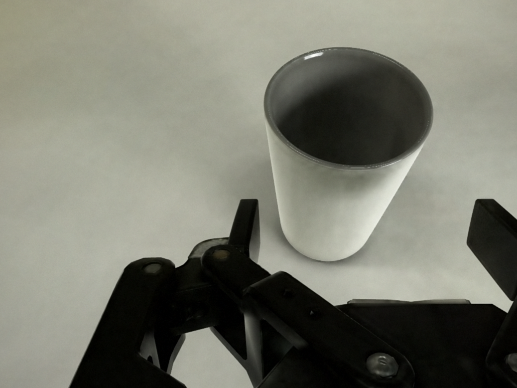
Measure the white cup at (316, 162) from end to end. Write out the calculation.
Actual span ≈ 12.2 cm
Edge pixels: (280, 225), (381, 54)
Apparent span = √((381 − 280)² + (225 − 54)²) = 199 px
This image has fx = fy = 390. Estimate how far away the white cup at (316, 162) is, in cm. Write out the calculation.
Depth = focal length × actual span / apparent span = 390 × 12.2 / 199 = 23.9 cm
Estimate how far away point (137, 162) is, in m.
0.331
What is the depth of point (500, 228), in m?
0.135
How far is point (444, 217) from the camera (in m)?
0.305
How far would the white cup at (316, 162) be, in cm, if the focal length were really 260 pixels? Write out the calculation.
Depth = focal length × actual span / apparent span = 260 × 12.2 / 199 = 15.9 cm
